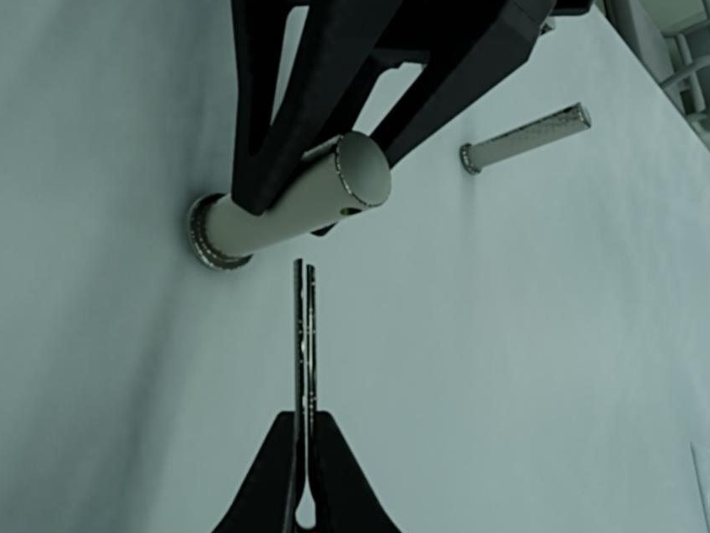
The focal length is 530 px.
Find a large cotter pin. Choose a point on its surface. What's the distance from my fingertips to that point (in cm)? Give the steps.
Where the fingertips would meet: at (304, 435), depth ≈ 10.4 cm
Large cotter pin: at (298, 322), depth ≈ 11.2 cm
Forward = object depth - fingertip depth = 11.2 - 10.4 = 0.8 cm
Right of the fingertips ≈ -0.1 cm
Down from the fingertips ≈ -2.0 cm
Straight-line distance = √(forward² + right² + down²) = √(0.8² + (-0.1)² + (-2.0)²) = 2.2 cm
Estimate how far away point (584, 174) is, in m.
0.423
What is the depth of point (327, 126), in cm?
16.6
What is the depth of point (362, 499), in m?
0.070
